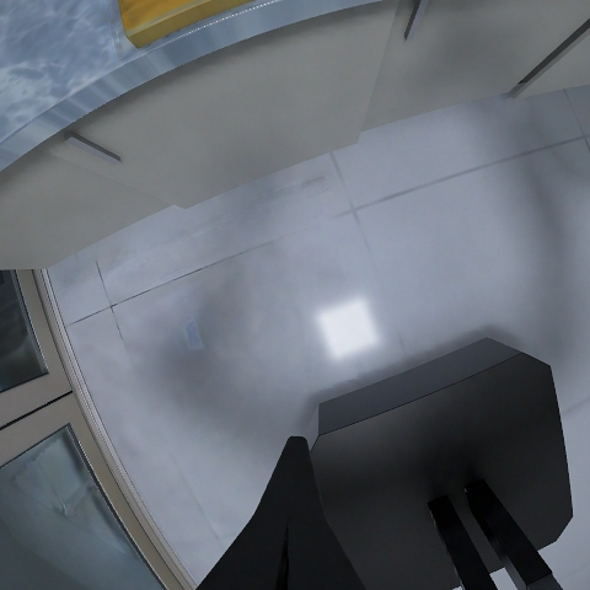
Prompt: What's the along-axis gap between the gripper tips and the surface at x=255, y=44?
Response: Approximately 394 mm.

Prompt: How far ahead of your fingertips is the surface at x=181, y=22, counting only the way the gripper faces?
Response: That'd be 247 mm.

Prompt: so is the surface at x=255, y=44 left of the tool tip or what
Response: Yes

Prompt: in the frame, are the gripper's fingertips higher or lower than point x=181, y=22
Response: In the frame, the gripper's fingertips appear lower than point x=181, y=22.

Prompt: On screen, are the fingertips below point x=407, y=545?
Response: No.

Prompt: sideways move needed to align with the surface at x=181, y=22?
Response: 99 mm left or so.

